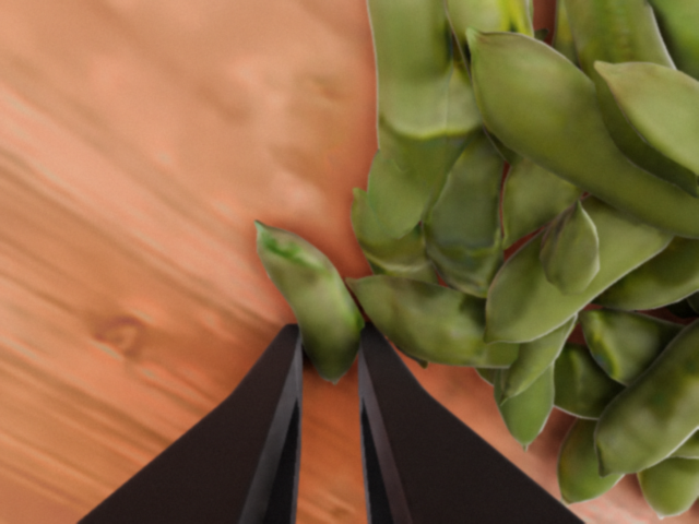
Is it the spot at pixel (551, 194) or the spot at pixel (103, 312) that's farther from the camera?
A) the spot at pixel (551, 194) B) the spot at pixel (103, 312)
B
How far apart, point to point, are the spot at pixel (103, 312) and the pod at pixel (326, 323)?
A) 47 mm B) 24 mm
A
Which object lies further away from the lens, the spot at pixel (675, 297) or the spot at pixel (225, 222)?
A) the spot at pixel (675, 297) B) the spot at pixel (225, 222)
B
